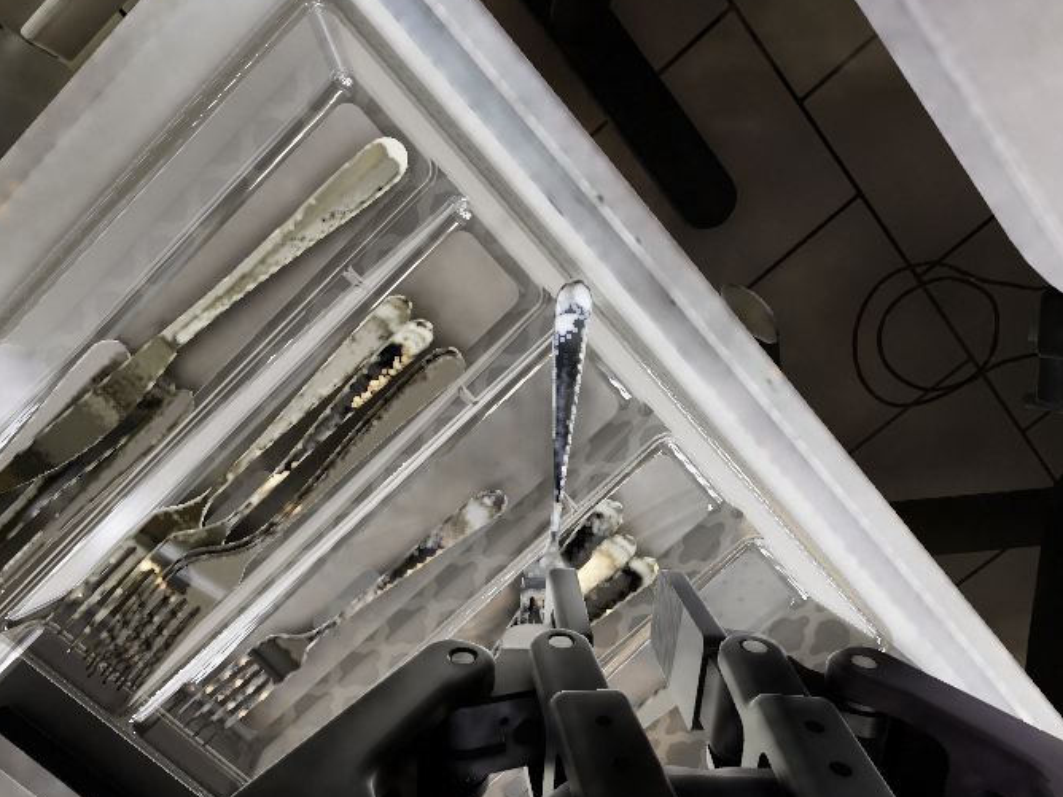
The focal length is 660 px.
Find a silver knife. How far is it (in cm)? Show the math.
Position in the image: (59, 435)
Endpoints: (4, 492), (402, 145)
Size in pixels = sqrt((402 - 4)^2 + (492 - 145)^2) = 528 px
Real size ≈ 21.8 cm
Depth = focal length * real size / size in pixels = 660 * 21.8 / 528 = 27.2 cm
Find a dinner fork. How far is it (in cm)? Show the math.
Position in the image: (333, 368)
Endpoints: (66, 620), (411, 304)
Size in pixels = sqrt((411 - 66)^2 + (620 - 304)^2) = 468 px
Real size ≈ 19.8 cm
Depth = focal length * real size / size in pixels = 660 * 19.8 / 468 = 27.9 cm
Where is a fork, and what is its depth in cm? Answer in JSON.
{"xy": [212, 551], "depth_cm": 28.0}
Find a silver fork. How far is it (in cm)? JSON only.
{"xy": [575, 322], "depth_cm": 23.6}
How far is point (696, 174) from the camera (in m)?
0.88
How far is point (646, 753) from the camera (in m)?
0.09
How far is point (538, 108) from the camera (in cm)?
18.1
